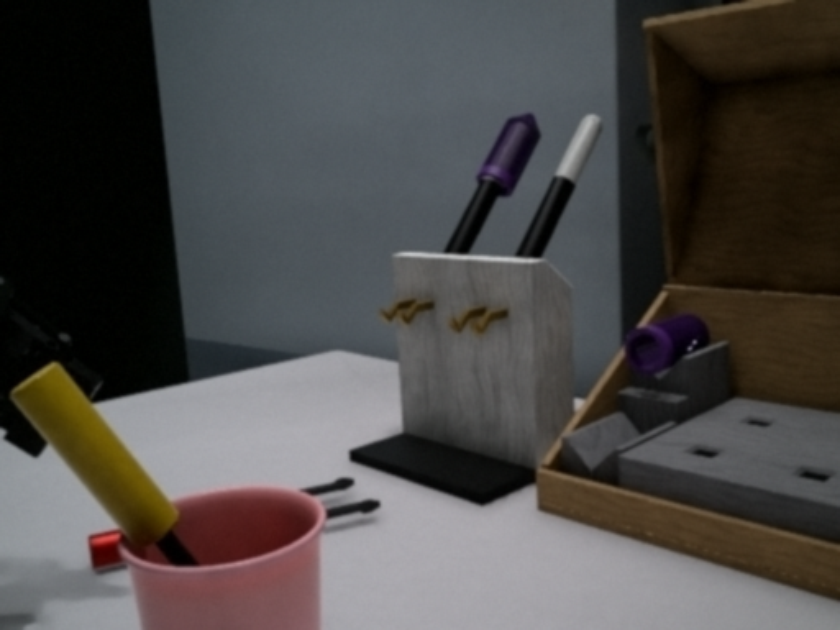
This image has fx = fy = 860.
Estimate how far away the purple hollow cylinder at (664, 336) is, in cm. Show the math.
Actual size ≈ 2.7 cm
Edges: (659, 321), (674, 364)
Size in the image = sqrt((674 - 659)^2 + (364 - 321)^2) = 46 px
Distance from the camera = focal length * actual size / size in the image = 860 * 2.7 / 46 = 50.5 cm
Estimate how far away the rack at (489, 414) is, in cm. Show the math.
Actual size ≈ 14.8 cm
Edges: (449, 495), (498, 257)
Size in the image = sqrt((498 - 449)^2 + (495 - 257)^2) = 243 px
Distance from the camera = focal length * actual size / size in the image = 860 * 14.8 / 243 = 52.4 cm
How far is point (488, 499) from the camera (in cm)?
50.6
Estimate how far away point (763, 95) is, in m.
0.558
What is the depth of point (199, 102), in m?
1.228
